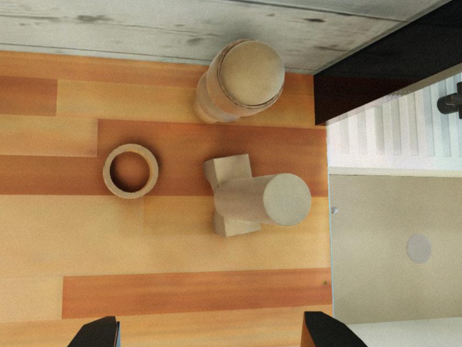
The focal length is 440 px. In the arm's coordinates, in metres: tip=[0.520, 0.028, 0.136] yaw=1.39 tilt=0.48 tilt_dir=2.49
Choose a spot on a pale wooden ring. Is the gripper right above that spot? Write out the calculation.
Pale wooden ring: at (136, 194)
Spot straight below the gripper: (132, 254)
Error right in the image ≈ 0.001 m
Error up in the image ≈ 0.045 m
Image right, in the arm's axes = (cos(yaw), sin(yaw)) = (cos(1.39), sin(1.39)) = (0.180, 0.984)
Image up, in the arm's axes = (-sin(yaw), cos(yaw)) = (-0.984, 0.180)
Move = error right × image right + error up × image up = 0.001 × (0.180, 0.984) + 0.045 × (-0.984, 0.180) = (-0.044, 0.009) m
Target = tip + move = (0.520, 0.028) + (-0.044, 0.009) = (0.476, 0.037) m
Length of the move = √((-0.044)² + 0.009²) = 0.045 m
Lined up (within 0.02 m)? 0.045 ≥ 0.02, so no
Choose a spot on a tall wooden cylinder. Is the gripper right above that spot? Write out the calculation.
Tall wooden cylinder: at (270, 200)
Spot straight below the gripper: (132, 254)
Error right in the image ≈ 0.061 m
Error up in the image ≈ 0.041 m
Image right, in the arm's axes = (cos(yaw), sin(yaw)) = (cos(1.39), sin(1.39)) = (0.180, 0.984)
Image up, in the arm's axes = (-sin(yaw), cos(yaw)) = (-0.984, 0.180)
Move = error right × image right + error up × image up = 0.061 × (0.180, 0.984) + 0.041 × (-0.984, 0.180) = (-0.029, 0.067) m
Target = tip + move = (0.520, 0.028) + (-0.029, 0.067) = (0.491, 0.095) m
Length of the move = √((-0.029)² + 0.067²) = 0.073 m
Lined up (within 0.02 m)? 0.073 ≥ 0.02, so no
